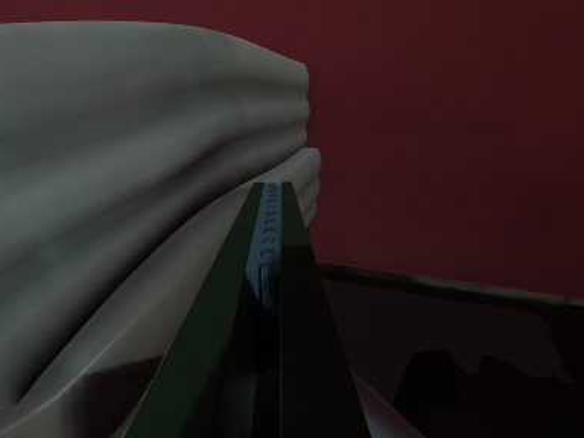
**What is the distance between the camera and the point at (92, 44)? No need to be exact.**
0.07 metres

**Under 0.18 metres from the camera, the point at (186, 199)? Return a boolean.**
True

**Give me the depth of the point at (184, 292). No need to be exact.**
0.09 metres

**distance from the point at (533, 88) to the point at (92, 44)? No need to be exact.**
0.39 metres

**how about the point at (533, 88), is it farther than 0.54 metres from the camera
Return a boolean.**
False

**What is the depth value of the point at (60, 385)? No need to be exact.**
0.07 metres

